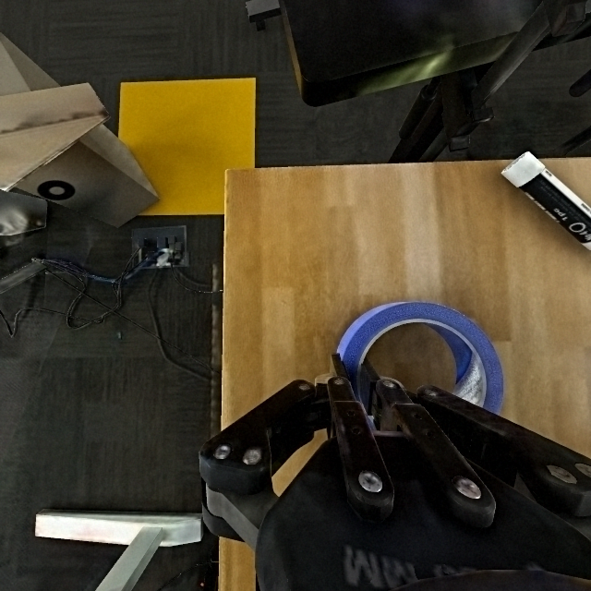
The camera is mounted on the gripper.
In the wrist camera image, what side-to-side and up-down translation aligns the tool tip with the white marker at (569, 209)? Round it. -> right 16 centimeters, up 11 centimeters
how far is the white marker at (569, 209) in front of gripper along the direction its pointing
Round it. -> 3 centimeters
